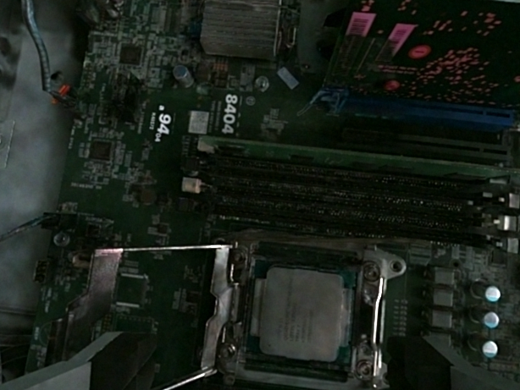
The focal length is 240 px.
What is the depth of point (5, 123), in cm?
15.2
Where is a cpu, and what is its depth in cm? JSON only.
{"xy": [276, 325], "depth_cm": 12.0}
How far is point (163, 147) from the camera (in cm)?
13.7
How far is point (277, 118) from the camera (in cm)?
13.7
